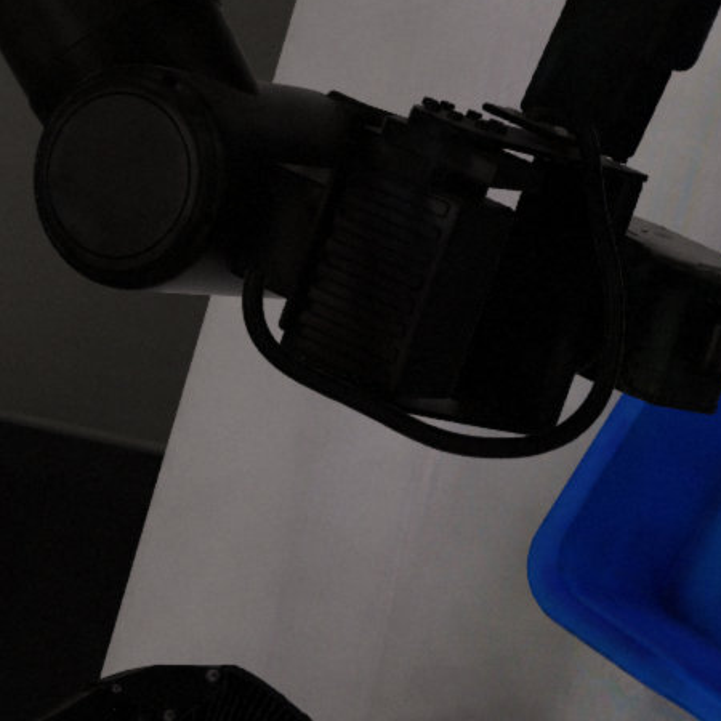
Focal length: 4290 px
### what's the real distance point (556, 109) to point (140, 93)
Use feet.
0.5 feet

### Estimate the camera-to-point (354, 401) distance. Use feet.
4.5 feet

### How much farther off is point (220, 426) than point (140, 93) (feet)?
1.5 feet

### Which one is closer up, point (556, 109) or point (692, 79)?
Point (556, 109)

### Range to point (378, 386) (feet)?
4.6 feet

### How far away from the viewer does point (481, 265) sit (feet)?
4.6 feet

